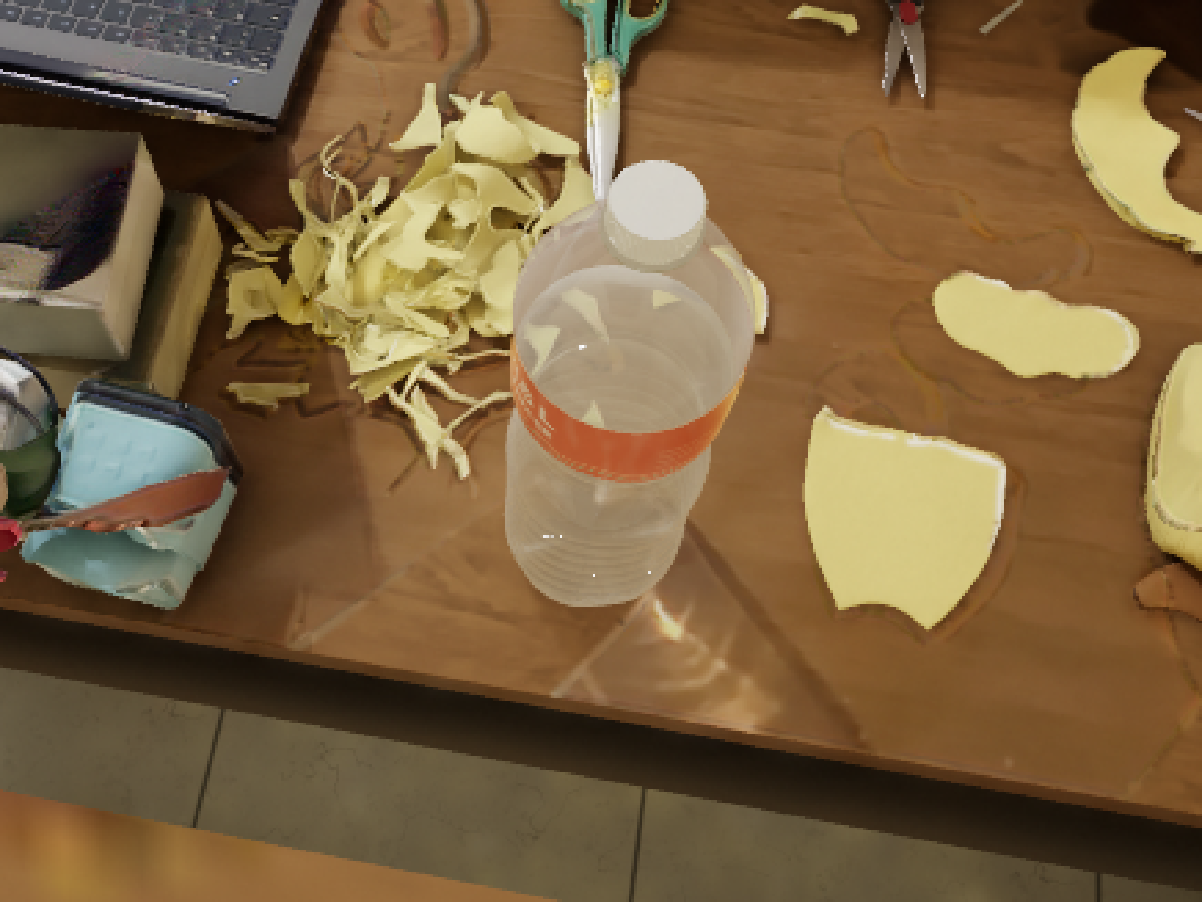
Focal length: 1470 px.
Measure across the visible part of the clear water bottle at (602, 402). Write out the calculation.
True span ≈ 8.0 cm
Edge pixels: (513, 398), (730, 410)
Span in pixels = √((730 − 513)² + (410 − 398)²) = 217 px
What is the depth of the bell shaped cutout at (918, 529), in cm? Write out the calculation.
True span ≈ 9.3 cm
Edge pixels: (805, 500), (991, 548)
Span in pixels = √((991 − 805)² + (548 − 500)²) = 192 px
Distance from the camera = focal length × true span ÷ span in pixels = 1470 × 9.3 ÷ 192 = 71.2 cm
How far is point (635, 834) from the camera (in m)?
1.328
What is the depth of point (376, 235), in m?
0.801
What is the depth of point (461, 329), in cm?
79.8
